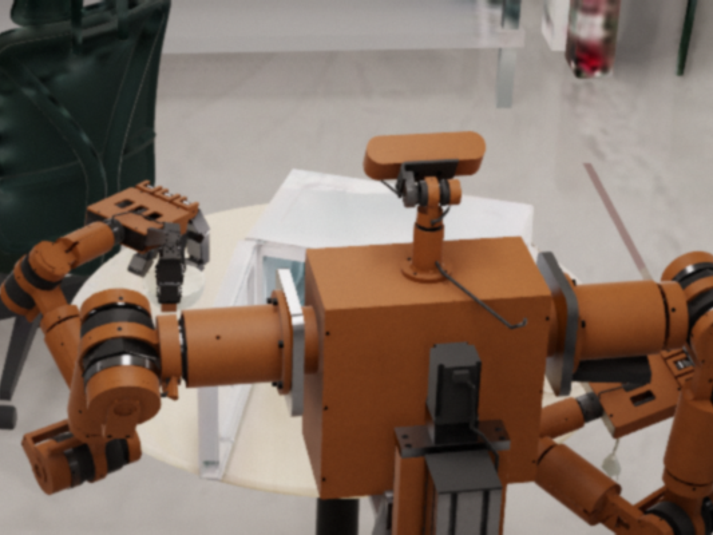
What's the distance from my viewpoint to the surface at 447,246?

2.5 m

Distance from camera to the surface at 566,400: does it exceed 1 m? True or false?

true

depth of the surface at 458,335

2.4 m

